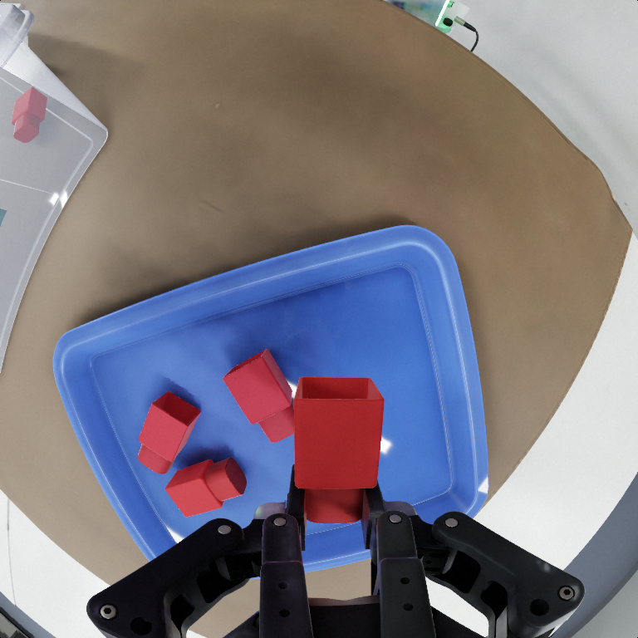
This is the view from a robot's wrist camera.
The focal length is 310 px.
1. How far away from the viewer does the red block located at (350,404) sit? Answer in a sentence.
It's 10.4 centimetres away.
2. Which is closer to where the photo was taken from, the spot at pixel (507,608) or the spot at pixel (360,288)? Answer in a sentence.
The spot at pixel (507,608) is nearer the lens.
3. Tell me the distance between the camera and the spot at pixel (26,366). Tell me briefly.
Maybe 22.2 centimetres.
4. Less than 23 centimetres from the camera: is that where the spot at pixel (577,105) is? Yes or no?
No.
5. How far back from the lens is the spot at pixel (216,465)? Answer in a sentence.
Its depth is about 21.6 centimetres.
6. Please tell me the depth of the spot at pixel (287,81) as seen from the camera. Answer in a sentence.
The spot at pixel (287,81) sits about 21.5 centimetres away.
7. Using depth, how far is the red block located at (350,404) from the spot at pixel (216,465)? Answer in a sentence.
It comes to 16.8 centimetres.
